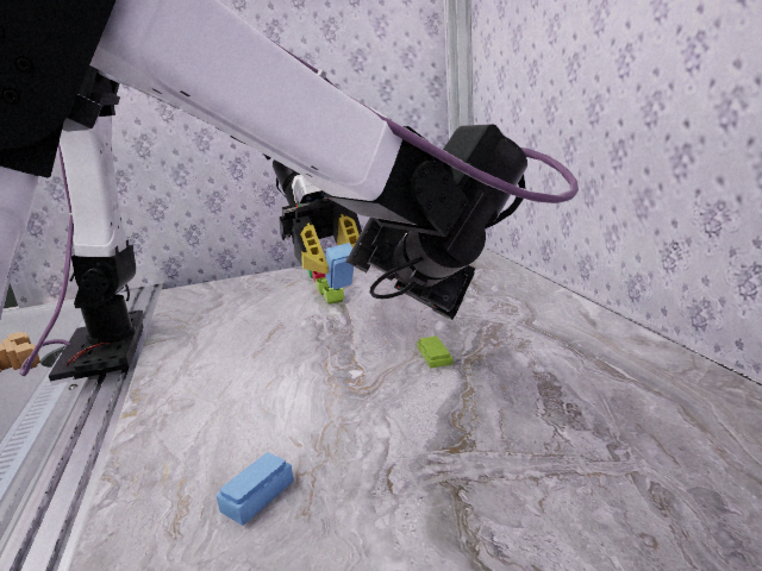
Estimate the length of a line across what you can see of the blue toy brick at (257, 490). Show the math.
Physical size ≈ 3.7 cm
Opposite edges: (241, 472), (268, 503)
Apparent size = √((268 − 241)² + (503 − 472)²) = 41 px
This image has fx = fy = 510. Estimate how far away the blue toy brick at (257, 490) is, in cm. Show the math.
Distance from the camera = focal length × physical size ÷ apparent size = 510 × 3.7 ÷ 41 = 46.0 cm
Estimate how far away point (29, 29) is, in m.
0.198
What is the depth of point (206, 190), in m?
1.083
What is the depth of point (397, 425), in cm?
55.6
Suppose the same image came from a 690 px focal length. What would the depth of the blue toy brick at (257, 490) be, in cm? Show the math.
Distance from the camera = focal length × physical size ÷ apparent size = 690 × 3.7 ÷ 41 = 62.3 cm
